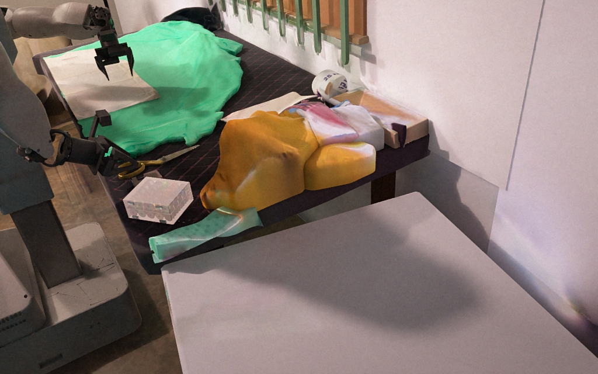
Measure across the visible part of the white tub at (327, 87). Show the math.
Physical size ≈ 10.9 cm
Edge pixels: (314, 94), (343, 75)
Apparent size = √((343 - 314)² + (94 - 75)²) = 35 px
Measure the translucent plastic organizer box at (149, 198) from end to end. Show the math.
Physical size ≈ 14.2 cm
Edge pixels: (126, 196), (189, 204)
Apparent size = √((189 - 126)² + (204 - 196)²) = 64 px
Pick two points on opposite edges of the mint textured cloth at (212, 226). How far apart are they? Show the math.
Physical size ≈ 24.2 cm
Edge pixels: (150, 248), (256, 212)
Apparent size = √((256 - 150)² + (248 - 212)²) = 112 px
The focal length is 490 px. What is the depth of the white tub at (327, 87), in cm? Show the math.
Distance from the camera = focal length × physical size / apparent size = 490 × 10.9 / 35 = 152.6 cm
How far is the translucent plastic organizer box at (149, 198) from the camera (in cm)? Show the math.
Distance from the camera = focal length × physical size / apparent size = 490 × 14.2 / 64 = 108.7 cm
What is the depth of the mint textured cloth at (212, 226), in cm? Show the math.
Distance from the camera = focal length × physical size / apparent size = 490 × 24.2 / 112 = 105.9 cm
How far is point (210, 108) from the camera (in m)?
1.584
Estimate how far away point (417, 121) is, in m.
1.325
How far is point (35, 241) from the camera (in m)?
1.633
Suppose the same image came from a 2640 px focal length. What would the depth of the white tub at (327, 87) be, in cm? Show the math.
Distance from the camera = focal length × physical size / apparent size = 2640 × 10.9 / 35 = 822.2 cm
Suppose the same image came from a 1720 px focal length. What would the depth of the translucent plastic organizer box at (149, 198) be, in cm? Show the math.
Distance from the camera = focal length × physical size / apparent size = 1720 × 14.2 / 64 = 381.6 cm
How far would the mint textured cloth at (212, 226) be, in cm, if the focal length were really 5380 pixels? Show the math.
Distance from the camera = focal length × physical size / apparent size = 5380 × 24.2 / 112 = 1162.5 cm
